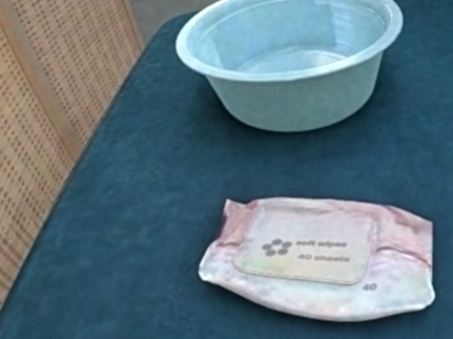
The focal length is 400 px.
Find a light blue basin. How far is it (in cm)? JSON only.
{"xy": [306, 27], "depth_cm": 54.2}
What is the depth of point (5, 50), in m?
0.732
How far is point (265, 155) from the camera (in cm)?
40.6
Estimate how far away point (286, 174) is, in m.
0.379
